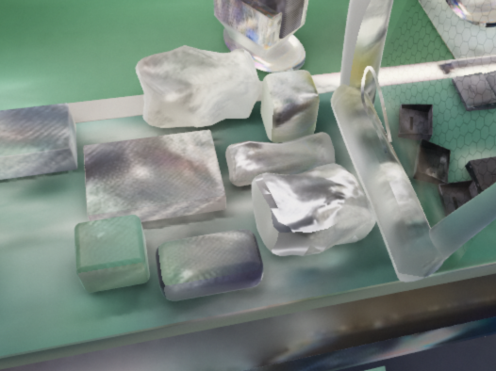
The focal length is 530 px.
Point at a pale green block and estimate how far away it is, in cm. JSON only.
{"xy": [106, 266], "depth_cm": 64.7}
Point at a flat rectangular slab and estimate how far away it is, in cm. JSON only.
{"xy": [184, 185], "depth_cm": 75.1}
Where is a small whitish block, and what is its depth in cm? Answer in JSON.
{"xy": [280, 107], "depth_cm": 78.1}
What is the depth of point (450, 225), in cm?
63.8
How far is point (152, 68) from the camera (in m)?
0.778
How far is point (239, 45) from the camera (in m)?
0.968
